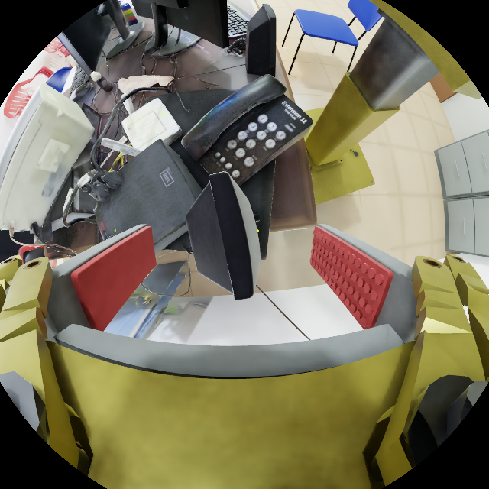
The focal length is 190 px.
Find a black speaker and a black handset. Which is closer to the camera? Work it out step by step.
Black speaker: at (238, 236), depth ≈ 12.6 cm
Black handset: at (199, 145), depth ≈ 27.9 cm
Depths: 12.6 < 27.9
Closer to the camera: black speaker
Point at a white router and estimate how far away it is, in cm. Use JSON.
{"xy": [152, 120], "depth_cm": 29.4}
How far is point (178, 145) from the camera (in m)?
0.33
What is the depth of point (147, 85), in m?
0.39
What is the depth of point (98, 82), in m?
0.34
